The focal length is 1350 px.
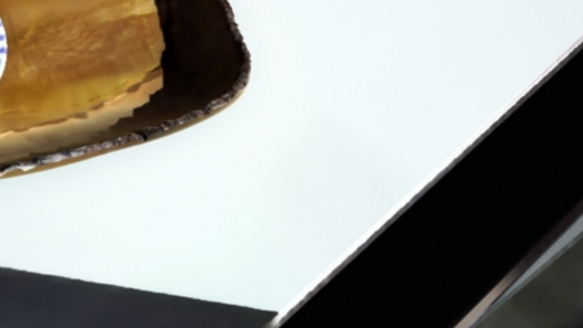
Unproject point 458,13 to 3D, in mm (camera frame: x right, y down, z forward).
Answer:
(166, -149, 1350)

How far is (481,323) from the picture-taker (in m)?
1.053

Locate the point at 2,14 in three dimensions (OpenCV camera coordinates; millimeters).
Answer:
(-263, -136, 1222)

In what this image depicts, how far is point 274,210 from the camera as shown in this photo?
4.013 ft

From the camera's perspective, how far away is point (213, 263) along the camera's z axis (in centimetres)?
119.0

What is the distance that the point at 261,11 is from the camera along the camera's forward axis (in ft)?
4.274

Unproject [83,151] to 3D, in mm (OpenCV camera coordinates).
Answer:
(-178, -10, 1147)

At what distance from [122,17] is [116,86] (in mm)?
72

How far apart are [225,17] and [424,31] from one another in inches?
8.54

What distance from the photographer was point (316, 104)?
127.5 cm

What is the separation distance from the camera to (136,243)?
1.182 metres

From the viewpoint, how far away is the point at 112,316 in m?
1.151

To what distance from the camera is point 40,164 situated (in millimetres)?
1132

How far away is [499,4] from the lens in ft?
4.476
